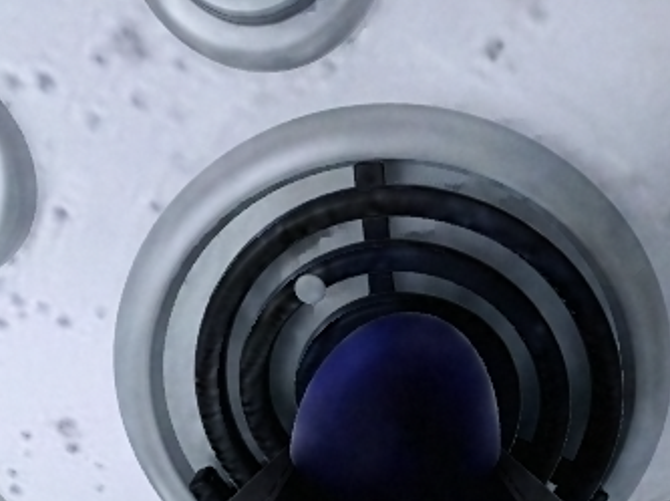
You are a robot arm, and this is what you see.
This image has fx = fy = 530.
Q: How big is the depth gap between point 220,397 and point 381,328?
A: ~2.9 centimeters
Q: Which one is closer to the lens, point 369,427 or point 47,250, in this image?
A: Point 369,427
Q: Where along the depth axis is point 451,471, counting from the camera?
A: ~8.1 centimeters
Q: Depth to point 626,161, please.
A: ~11.5 centimeters
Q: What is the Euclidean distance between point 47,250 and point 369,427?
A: ~9.6 centimeters
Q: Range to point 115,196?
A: ~13.1 centimeters
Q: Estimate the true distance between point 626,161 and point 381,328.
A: ~7.0 centimeters
